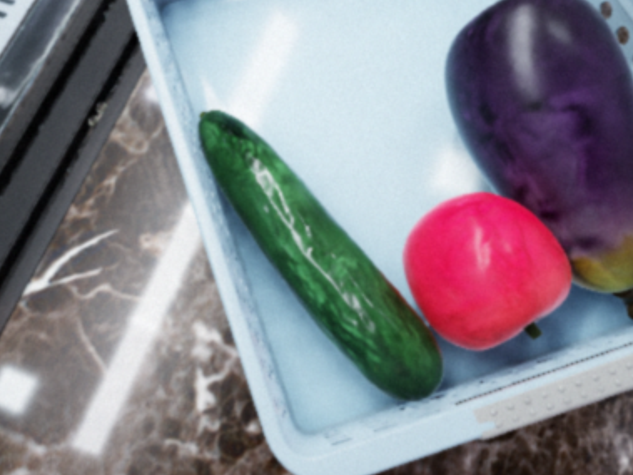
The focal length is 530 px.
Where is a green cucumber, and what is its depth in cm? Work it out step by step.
Pixel: (304, 231)
Edges: (198, 123), (431, 394)
Size in the image = sqrt((431 - 198)^2 + (394 - 123)^2) = 357 px
Physical size ≈ 17.0 cm
Distance from the camera = focal length * physical size / size in the image = 530 * 17.0 / 357 = 25.2 cm
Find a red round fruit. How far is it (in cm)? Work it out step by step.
Pixel: (480, 260)
Edges: (422, 314), (549, 229)
Size in the image = sqrt((549 - 422)^2 + (314 - 229)^2) = 153 px
Physical size ≈ 5.9 cm
Distance from the camera = focal length * physical size / size in the image = 530 * 5.9 / 153 = 20.4 cm
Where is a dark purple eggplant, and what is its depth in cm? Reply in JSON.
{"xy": [513, 92], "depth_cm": 22.1}
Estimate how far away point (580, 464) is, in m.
0.24
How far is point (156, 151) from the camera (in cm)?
30.3
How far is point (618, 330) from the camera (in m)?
0.25
